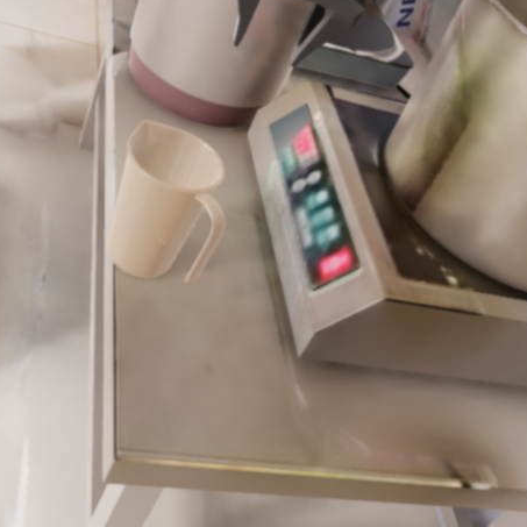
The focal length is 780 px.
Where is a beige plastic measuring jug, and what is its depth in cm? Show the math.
Pixel: (171, 161)
Opposite edges: (157, 275), (186, 131)
Apparent size = √((186 - 157)² + (275 - 131)²) = 147 px
True size ≈ 14.3 cm
Depth = focal length · true size / apparent size = 780 · 14.3 / 147 = 75.9 cm
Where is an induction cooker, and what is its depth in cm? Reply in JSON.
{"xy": [323, 150], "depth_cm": 85.2}
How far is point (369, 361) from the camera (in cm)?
75.6
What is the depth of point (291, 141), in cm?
88.8
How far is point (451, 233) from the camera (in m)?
0.77
